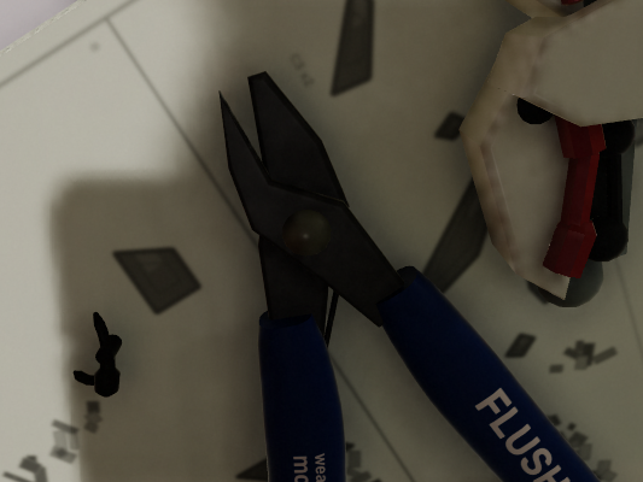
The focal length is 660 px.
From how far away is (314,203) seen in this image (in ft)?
0.308

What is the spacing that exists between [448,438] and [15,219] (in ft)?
0.262

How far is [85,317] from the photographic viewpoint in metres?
0.106

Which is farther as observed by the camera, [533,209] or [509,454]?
[509,454]

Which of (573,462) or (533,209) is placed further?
(573,462)

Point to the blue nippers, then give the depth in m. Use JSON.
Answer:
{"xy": [425, 339], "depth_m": 0.100}

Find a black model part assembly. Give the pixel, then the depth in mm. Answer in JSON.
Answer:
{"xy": [110, 347], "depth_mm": 103}

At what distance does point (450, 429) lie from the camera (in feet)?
0.378

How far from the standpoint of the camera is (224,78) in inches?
3.71

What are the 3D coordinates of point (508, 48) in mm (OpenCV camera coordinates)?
(25, -25, 86)

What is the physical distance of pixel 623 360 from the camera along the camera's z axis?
11.1 centimetres

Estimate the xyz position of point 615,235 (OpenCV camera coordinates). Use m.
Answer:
(0.039, -0.001, 0.086)

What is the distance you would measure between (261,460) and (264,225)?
0.046 metres

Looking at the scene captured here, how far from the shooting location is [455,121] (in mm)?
97

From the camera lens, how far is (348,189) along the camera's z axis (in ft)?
0.329

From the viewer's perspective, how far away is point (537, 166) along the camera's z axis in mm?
84

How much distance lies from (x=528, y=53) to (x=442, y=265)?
0.038m

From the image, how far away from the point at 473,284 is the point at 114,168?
2.31 inches
